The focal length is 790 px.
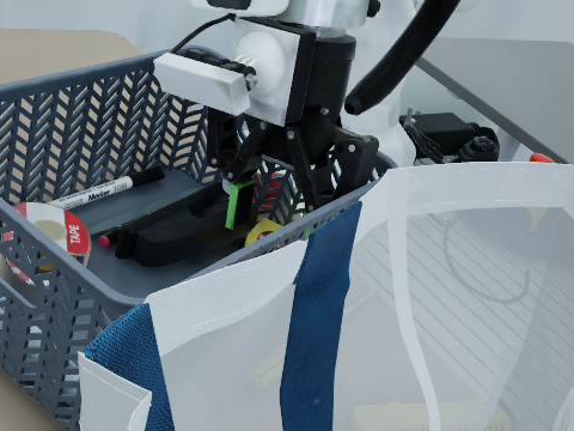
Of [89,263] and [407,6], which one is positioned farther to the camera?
[407,6]

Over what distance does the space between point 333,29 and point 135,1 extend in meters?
1.852

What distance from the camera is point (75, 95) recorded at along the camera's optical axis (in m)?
0.595

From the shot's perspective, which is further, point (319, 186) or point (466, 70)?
point (466, 70)

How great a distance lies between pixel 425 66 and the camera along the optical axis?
1396 mm

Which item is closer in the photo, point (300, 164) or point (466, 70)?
point (300, 164)

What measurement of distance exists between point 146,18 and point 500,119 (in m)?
1.357

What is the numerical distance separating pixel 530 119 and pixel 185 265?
2.785 feet

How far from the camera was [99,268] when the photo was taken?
0.604m

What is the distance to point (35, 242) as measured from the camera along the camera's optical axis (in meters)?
0.425

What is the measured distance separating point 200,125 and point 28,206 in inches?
7.33

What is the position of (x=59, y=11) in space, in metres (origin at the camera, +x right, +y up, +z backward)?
(-0.621, 0.556, -2.155)

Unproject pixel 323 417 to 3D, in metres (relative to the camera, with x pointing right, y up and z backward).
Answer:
(0.017, -0.092, -0.364)

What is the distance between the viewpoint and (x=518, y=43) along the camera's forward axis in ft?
5.468

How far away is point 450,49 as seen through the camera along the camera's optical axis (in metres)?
1.485

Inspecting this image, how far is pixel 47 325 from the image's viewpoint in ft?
1.458

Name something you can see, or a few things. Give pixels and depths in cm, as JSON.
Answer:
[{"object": "marker pen", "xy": [87, 195], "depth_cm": 65.4}, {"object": "blue-grey basket", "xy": [93, 287], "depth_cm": 40.7}, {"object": "black stapler", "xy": [163, 241], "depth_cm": 60.8}]

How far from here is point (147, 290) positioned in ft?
1.972
